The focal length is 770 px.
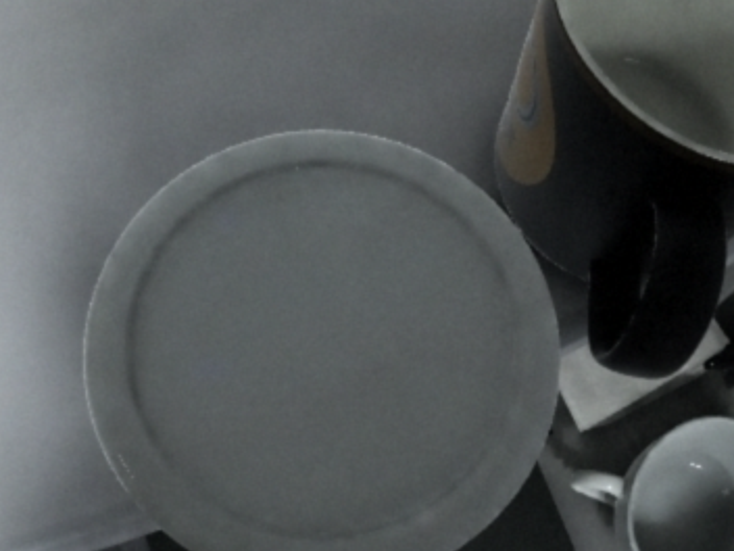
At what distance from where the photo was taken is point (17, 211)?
0.242m

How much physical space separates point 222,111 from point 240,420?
163mm

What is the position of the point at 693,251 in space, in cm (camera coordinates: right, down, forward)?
(7.1, -0.3, 15.9)

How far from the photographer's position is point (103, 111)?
0.256 metres

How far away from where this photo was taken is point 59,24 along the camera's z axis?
268 mm

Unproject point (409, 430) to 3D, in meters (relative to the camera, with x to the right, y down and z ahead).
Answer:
(0.007, 0.024, 0.120)

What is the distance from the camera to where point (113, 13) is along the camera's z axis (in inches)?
10.63

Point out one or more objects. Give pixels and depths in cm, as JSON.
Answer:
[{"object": "black mug", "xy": [655, 151], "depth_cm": 16.4}]

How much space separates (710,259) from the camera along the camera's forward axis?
159mm

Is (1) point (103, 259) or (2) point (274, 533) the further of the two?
(1) point (103, 259)

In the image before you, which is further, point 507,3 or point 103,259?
point 507,3

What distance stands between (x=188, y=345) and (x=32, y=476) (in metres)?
0.127

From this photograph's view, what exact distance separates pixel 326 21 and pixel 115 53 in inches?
3.12

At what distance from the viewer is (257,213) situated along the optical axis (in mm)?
131

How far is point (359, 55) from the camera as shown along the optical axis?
268 millimetres

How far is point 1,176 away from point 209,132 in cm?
7.6

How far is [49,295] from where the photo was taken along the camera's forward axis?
0.233m

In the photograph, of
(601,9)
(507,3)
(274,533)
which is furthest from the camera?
(507,3)
